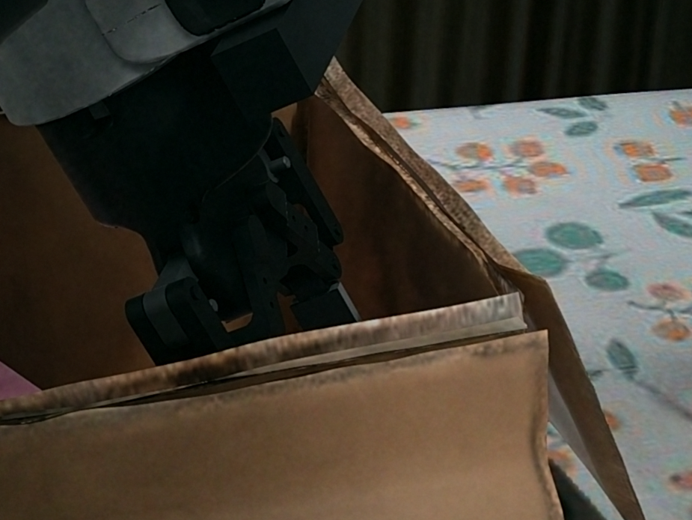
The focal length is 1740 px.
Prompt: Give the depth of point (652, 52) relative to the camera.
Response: About 141.6 cm

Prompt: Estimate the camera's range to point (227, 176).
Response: About 59.8 cm

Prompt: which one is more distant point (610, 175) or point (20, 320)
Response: Point (610, 175)

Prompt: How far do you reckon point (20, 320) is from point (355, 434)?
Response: About 22.8 cm

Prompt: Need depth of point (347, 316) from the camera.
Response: About 69.1 cm

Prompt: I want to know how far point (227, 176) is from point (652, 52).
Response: About 87.8 cm

